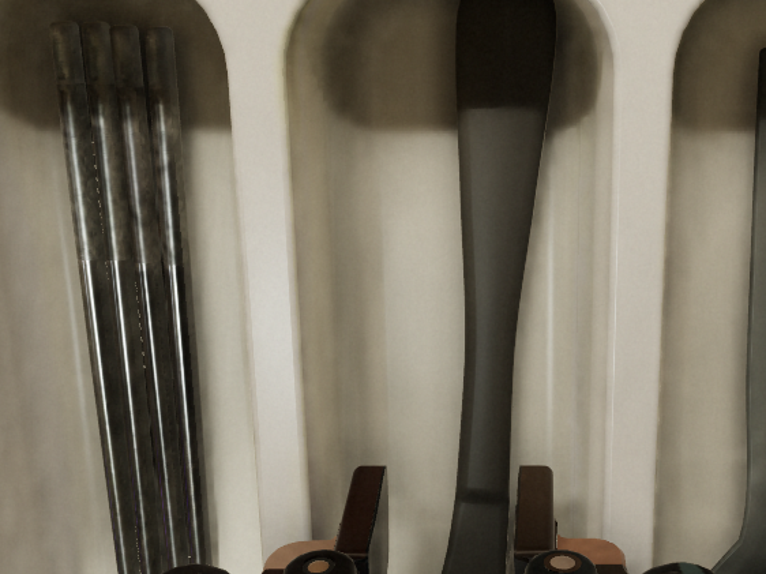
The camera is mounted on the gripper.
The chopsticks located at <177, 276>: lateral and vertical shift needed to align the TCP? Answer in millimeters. Correction is 58 mm left and 48 mm up.
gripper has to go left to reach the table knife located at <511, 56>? No
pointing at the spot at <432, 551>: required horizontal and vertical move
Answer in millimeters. Move the gripper 7 mm left and 19 mm down.
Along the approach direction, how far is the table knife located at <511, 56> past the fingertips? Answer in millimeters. Looks like 7 mm.
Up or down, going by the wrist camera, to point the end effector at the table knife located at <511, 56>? In the picture, up.
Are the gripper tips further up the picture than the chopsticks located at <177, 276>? No.
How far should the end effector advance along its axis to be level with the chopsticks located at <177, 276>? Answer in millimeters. Roughly 8 mm ahead of the tips.
